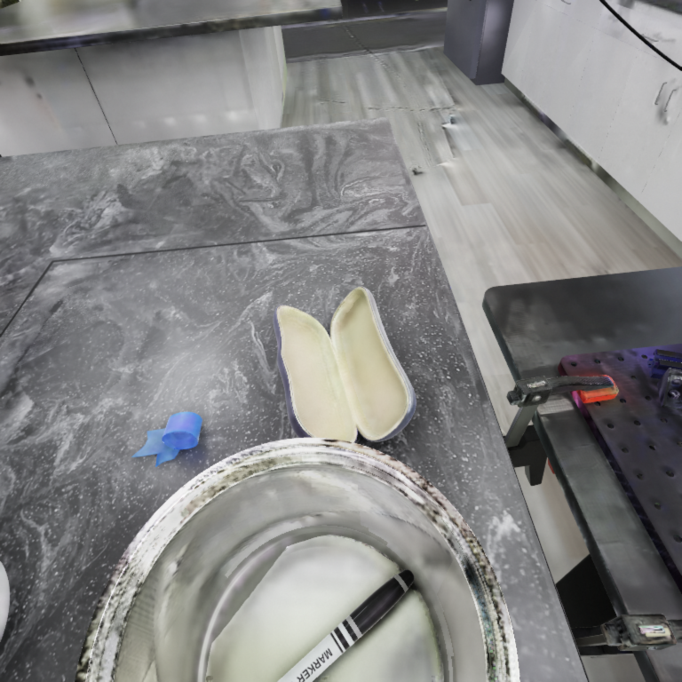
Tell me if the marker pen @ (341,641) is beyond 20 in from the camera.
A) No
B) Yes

A)

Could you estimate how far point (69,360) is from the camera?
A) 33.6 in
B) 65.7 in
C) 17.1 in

C)

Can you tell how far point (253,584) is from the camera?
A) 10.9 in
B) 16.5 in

A)

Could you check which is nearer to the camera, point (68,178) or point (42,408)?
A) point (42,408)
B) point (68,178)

A)

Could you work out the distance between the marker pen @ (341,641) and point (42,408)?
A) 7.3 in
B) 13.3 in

B)

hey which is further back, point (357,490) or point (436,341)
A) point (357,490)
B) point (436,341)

B)

